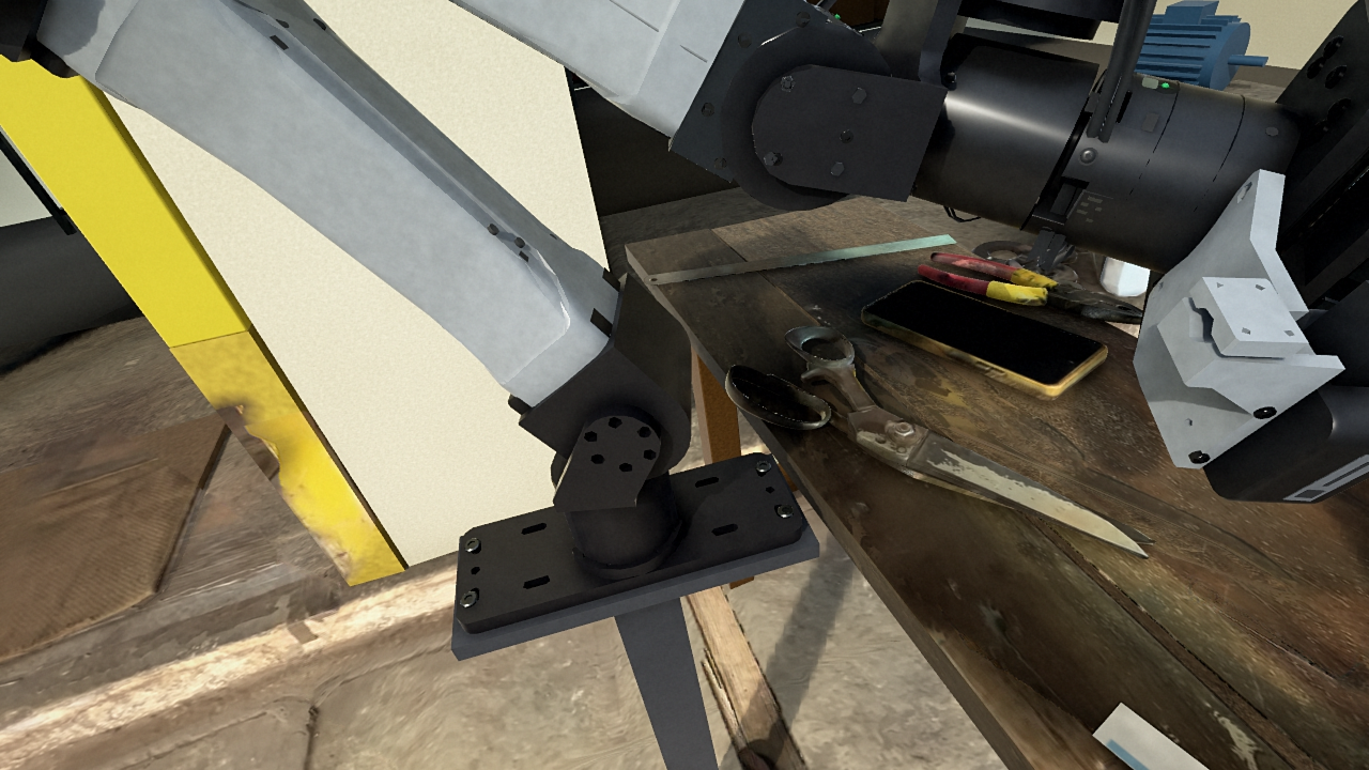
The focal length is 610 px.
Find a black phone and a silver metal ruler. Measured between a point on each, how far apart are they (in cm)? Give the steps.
Black phone: pixel (1061, 363), depth ≈ 44.1 cm
Silver metal ruler: pixel (662, 278), depth ≈ 64.4 cm
Offset across the image ≈ 30.9 cm
Depth offset = 64.4 − 44.1 = 20.3 cm
Straight-line distance = √(offset across the image² + depth offset²) = √(30.9² + 20.3²) = 37.0 cm
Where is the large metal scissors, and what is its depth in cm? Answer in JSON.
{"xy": [910, 450], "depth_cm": 38.7}
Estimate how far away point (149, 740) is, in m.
0.88
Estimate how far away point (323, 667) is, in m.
0.92
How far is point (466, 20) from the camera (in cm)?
59.3
